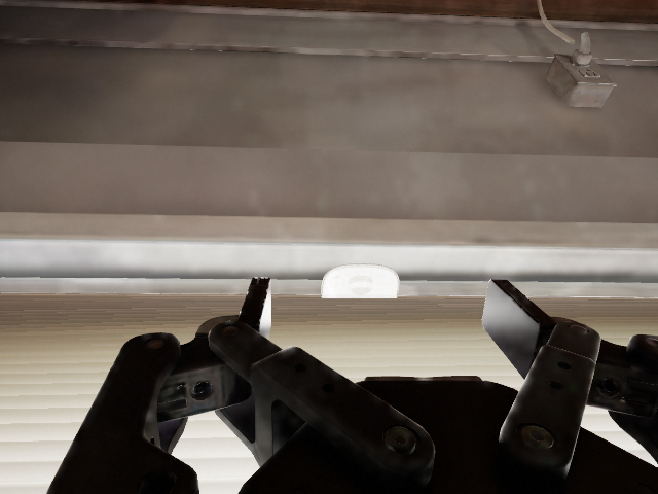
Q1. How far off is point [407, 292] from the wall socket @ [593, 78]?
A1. approx. 63.5 centimeters

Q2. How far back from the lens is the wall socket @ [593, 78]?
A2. approx. 67.5 centimeters

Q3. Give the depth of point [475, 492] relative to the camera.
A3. approx. 6.9 centimeters

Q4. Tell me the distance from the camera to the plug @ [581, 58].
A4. approx. 69.4 centimeters

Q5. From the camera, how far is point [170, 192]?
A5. approx. 36.9 centimeters

